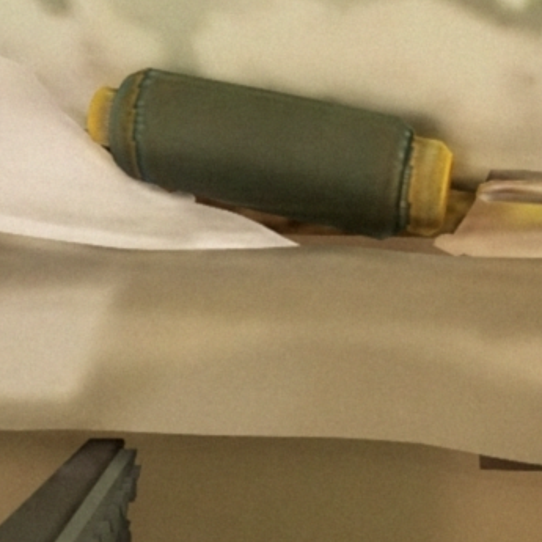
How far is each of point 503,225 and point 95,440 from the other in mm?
78

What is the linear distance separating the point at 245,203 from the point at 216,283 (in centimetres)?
3.1

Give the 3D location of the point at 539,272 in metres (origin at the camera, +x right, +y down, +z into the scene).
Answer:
(0.036, 0.000, 0.128)

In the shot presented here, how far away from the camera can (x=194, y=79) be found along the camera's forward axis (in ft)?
0.537

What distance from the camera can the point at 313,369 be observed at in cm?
12.3

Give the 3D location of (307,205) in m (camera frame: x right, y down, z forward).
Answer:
(0.006, -0.011, 0.156)

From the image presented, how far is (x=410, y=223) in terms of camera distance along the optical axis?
0.506ft

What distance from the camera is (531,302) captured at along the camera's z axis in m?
0.124

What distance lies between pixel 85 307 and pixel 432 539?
0.058 metres

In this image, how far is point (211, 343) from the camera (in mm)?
129

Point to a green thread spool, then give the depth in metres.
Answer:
(161, 120), 0.159 metres

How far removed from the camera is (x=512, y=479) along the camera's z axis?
0.119 m

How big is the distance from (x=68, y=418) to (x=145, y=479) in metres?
0.013

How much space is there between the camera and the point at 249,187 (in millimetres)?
158

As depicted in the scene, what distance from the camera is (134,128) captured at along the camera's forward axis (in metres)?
0.161
